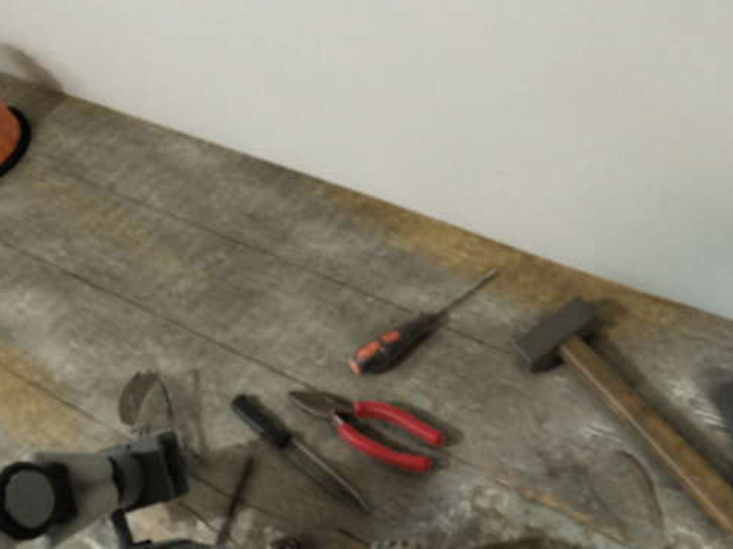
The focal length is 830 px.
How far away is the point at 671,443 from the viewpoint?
835mm

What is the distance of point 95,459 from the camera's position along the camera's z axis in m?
0.772

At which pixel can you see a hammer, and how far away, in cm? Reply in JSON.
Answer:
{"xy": [703, 479], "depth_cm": 81.0}

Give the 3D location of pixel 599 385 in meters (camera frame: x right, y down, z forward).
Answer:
(0.248, 0.118, 0.884)

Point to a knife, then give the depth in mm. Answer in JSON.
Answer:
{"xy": [297, 450], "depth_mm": 938}

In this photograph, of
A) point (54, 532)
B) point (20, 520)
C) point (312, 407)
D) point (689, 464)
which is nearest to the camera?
point (20, 520)

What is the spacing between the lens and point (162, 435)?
862mm

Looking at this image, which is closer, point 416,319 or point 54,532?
point 54,532

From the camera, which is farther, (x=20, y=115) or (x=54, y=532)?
(x=20, y=115)

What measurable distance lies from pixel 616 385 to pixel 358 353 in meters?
0.286

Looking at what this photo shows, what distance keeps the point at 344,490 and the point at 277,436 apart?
0.100m

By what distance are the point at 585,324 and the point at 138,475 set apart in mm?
501

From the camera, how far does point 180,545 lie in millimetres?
244

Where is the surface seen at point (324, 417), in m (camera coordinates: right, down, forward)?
(-0.048, 0.162, 0.939)

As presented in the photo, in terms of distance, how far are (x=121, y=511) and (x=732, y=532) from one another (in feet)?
1.920

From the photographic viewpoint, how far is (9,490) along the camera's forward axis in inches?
25.65

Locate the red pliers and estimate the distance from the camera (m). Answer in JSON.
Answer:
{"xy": [326, 409], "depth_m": 0.941}

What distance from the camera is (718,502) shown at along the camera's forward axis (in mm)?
797

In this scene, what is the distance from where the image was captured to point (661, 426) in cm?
84.4

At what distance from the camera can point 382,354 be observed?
95.4 cm
